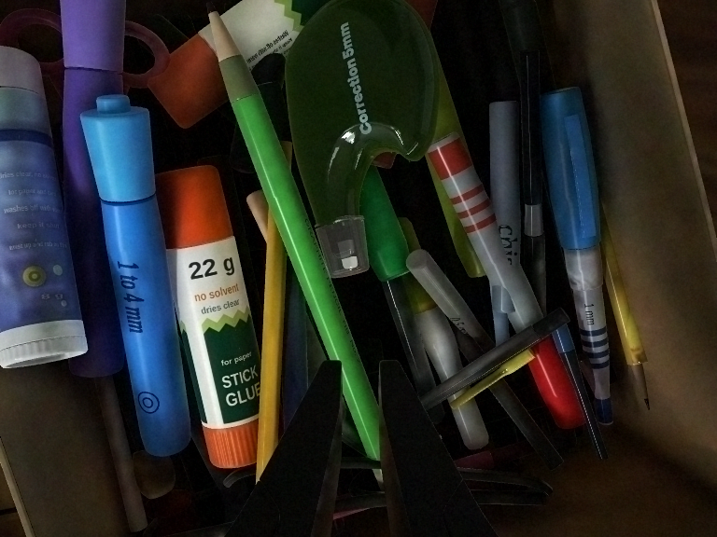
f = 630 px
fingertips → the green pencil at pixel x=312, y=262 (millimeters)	60
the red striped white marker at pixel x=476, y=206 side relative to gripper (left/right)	right
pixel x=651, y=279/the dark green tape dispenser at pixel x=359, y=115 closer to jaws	dark green tape dispenser at pixel x=359, y=115
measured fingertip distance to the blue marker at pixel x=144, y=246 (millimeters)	83
